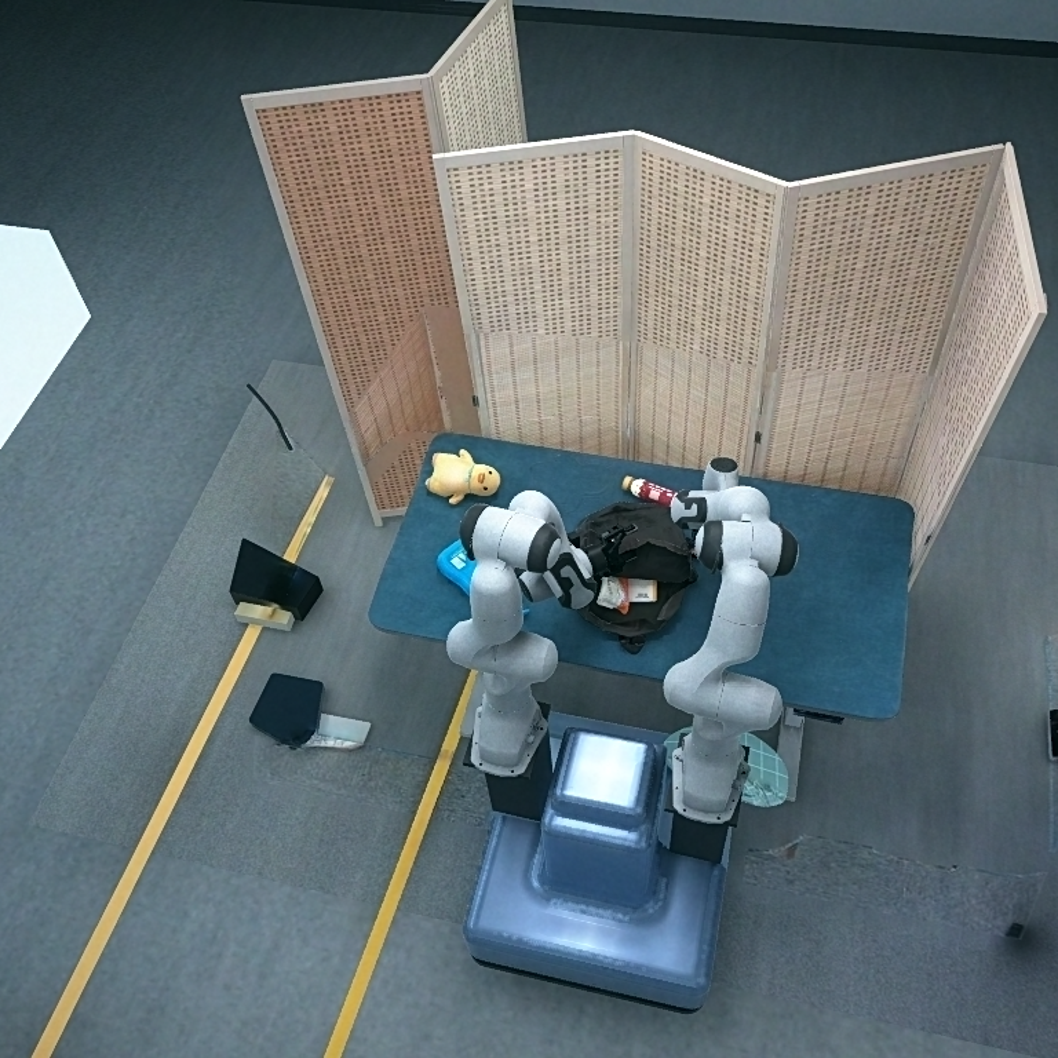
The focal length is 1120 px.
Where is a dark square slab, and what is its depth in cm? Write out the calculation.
Pixel: (299, 726)
Edges: (279, 742), (297, 676)
Apparent span = √((297 - 279)² + (742 - 676)²) = 68 px
Physical span ≈ 23.6 cm
Depth = focal length · physical span / apparent span = 1120 · 23.6 / 68 = 388.7 cm
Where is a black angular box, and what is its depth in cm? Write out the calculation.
Pixel: (261, 584)
Edges: (234, 568), (312, 607)
Apparent span = √((312 - 234)² + (607 - 568)²) = 87 px
Physical span ≈ 31.5 cm
Depth = focal length · physical span / apparent span = 1120 · 31.5 / 87 = 405.5 cm
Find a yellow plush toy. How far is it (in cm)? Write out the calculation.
Pixel: (449, 466)
Edges: (432, 461), (489, 495)
Apparent span = √((489 - 432)² + (495 - 461)²) = 66 px
Physical span ≈ 19.4 cm
Depth = focal length · physical span / apparent span = 1120 · 19.4 / 66 = 329.2 cm
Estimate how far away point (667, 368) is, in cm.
319.2
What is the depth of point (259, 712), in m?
3.67
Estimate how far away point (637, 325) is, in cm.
314.4
